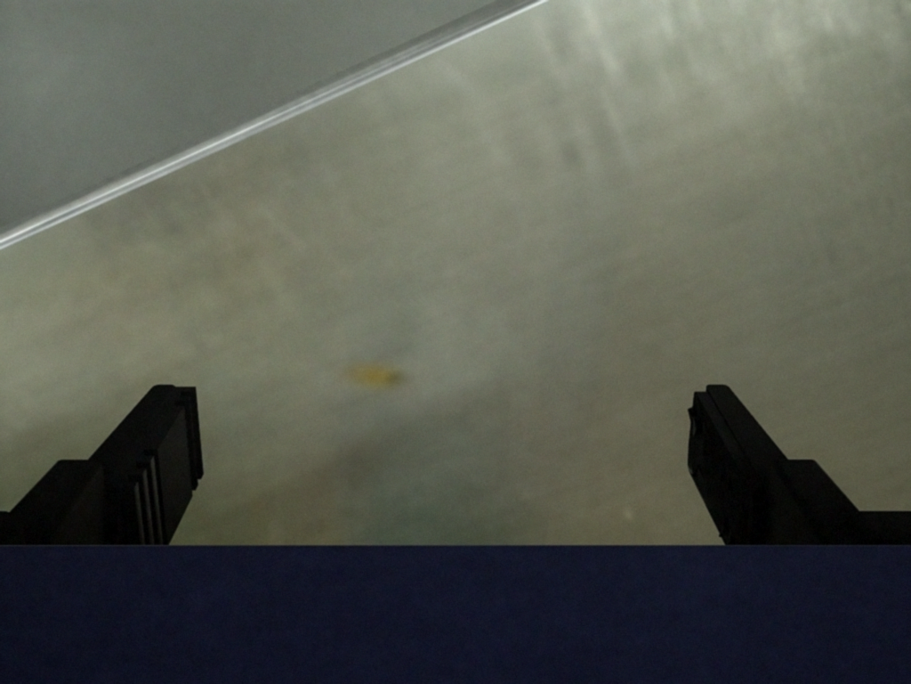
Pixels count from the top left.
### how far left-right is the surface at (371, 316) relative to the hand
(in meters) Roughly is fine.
0.02 meters to the left.

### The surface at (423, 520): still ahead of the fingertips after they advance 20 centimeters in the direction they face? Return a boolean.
False

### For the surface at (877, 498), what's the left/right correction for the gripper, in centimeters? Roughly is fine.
12 centimeters to the right.

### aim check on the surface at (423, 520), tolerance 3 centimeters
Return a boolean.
False

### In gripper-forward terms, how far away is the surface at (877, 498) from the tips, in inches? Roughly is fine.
About 4 inches.

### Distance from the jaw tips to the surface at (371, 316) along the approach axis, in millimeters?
About 102 millimeters.

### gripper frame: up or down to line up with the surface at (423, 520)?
Down.

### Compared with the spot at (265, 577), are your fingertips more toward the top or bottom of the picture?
Top.

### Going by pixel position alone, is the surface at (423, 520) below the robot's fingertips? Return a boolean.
True.

